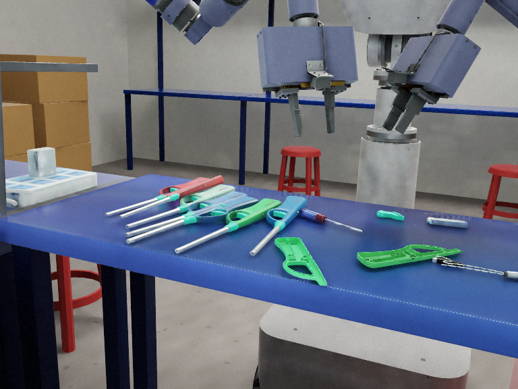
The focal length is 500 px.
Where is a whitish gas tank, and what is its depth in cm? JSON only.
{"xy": [434, 219], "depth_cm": 82.0}
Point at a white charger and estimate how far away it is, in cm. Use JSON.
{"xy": [45, 157], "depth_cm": 103.1}
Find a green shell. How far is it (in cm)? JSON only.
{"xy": [301, 255], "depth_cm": 66.3}
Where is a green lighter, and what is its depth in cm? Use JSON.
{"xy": [259, 211], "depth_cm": 81.3}
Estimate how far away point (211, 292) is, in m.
2.29
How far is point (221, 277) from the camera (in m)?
0.63
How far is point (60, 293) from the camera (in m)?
1.74
